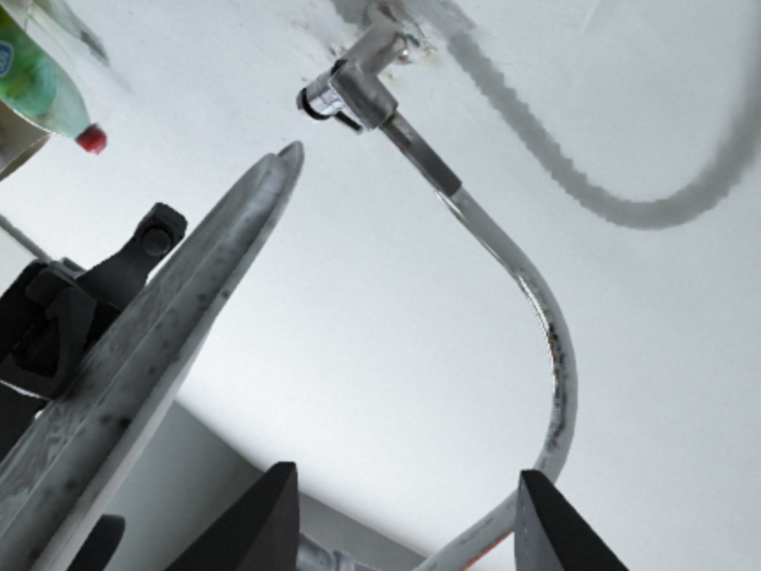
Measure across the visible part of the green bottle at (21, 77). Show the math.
True span ≈ 6.6 cm
Opposite edges: (1, 98), (46, 53)
Apparent span = √((46 - 1)² + (98 - 53)²) = 64 px
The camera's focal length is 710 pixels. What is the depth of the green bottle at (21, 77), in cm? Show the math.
Depth = focal length × true span / apparent span = 710 × 6.6 / 64 = 73.2 cm
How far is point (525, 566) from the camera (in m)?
0.095
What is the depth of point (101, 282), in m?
0.469
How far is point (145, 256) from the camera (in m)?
0.475
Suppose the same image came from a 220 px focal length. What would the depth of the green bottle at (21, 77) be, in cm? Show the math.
Depth = focal length × true span / apparent span = 220 × 6.6 / 64 = 22.7 cm
